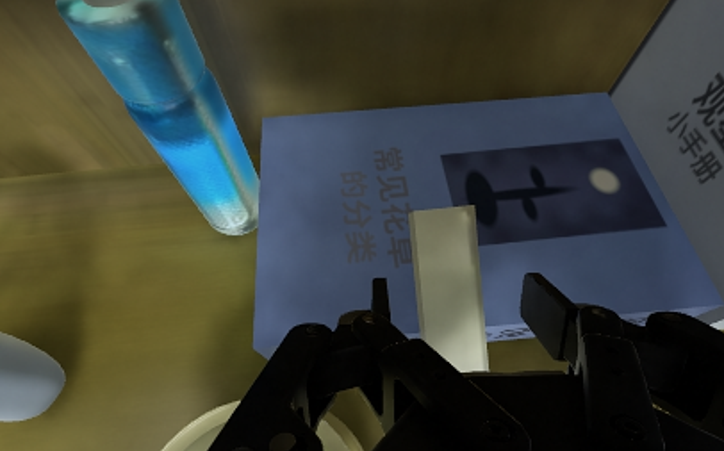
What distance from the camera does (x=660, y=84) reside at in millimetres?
237

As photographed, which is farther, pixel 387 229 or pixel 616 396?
pixel 387 229

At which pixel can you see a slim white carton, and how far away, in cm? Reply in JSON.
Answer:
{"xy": [453, 248], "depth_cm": 17.4}

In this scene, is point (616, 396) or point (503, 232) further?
point (503, 232)

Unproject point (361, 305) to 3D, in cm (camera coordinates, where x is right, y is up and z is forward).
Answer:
(0.0, -4.5, 19.7)

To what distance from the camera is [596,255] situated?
208mm

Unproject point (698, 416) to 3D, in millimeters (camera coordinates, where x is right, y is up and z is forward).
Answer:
(97, -55, 97)

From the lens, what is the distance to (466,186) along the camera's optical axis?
238mm

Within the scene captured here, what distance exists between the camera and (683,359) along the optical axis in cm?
10.3

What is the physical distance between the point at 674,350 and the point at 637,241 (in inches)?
5.23

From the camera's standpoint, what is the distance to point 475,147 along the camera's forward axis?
0.26 meters

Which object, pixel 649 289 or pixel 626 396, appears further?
pixel 649 289

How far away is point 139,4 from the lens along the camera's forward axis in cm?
14.8

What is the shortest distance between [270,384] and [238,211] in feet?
0.56

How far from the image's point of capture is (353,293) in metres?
0.20

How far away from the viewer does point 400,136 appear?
0.26m

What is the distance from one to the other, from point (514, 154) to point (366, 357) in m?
0.19

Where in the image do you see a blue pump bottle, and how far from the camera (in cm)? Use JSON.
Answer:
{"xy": [200, 145], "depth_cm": 19.4}

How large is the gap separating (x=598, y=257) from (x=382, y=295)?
0.15 m
